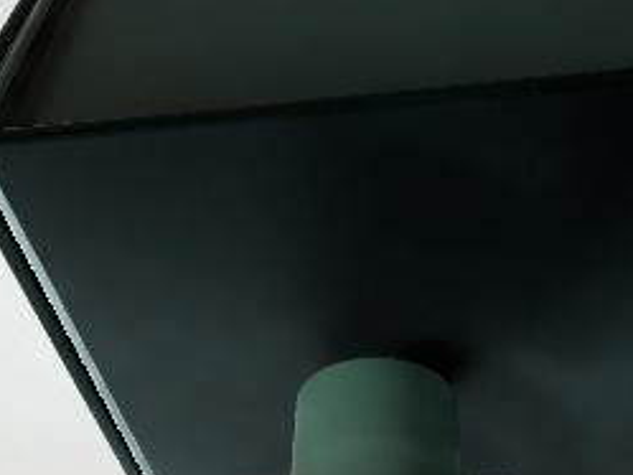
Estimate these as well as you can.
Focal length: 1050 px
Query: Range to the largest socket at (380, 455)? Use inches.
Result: Roughly 3.7 inches.
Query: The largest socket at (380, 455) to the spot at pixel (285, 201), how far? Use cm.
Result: Roughly 2.4 centimeters.
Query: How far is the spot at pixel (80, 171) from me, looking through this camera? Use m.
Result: Roughly 0.096 meters.
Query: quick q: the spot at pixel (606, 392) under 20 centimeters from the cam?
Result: Yes.
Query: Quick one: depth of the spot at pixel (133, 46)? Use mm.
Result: Roughly 107 millimeters.
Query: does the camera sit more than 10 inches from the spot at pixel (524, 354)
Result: No.
